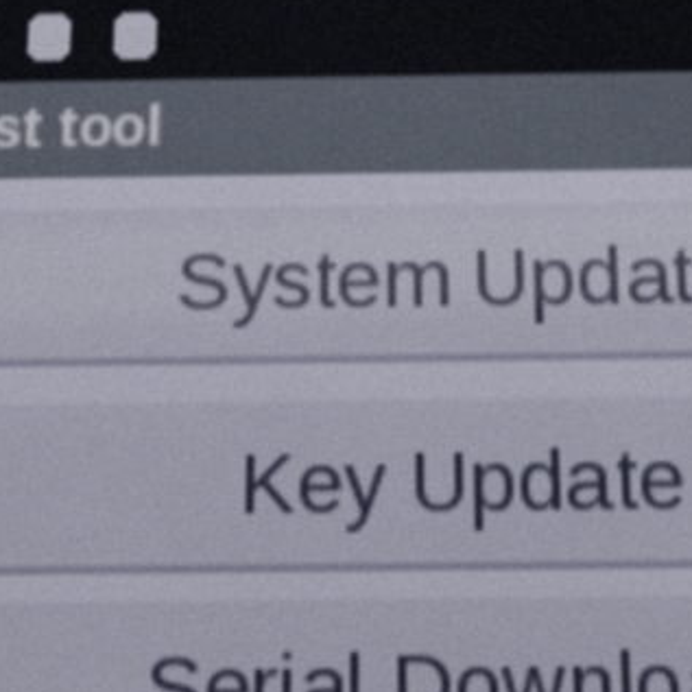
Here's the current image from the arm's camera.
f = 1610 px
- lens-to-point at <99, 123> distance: 7 centimetres
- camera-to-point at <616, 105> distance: 7 centimetres
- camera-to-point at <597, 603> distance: 7 centimetres
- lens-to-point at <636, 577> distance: 7 centimetres
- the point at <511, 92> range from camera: 7 centimetres
